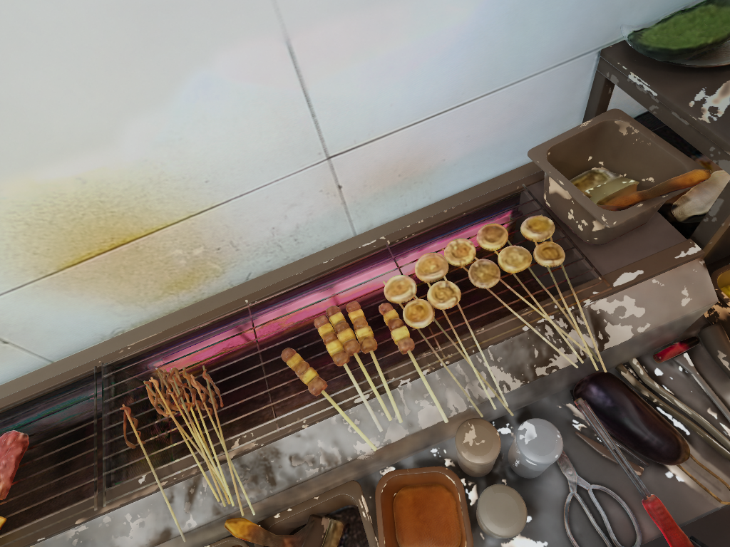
point-to-point distance the red handled utensil at x=661, y=512–the purple eggplant at x=604, y=391	7.0 in
the red handled utensil at x=661, y=512 camera range	22.8 in
real distance the mushroom skewer at x=540, y=226 to the spot at pixel x=110, y=417	27.6 in
lens-to-mushroom skewer at x=540, y=226 distance	25.5 in
direct distance the spot at pixel x=592, y=110–the spot at pixel x=669, y=56	6.6 in
farther item, the spot at pixel x=418, y=367 vs the purple eggplant at x=604, y=391	the purple eggplant at x=604, y=391
distance the spot at pixel x=491, y=501 to the spot at pixel x=526, y=205	18.1 in
the spot at pixel x=719, y=126 distance from viewpoint	21.8 in
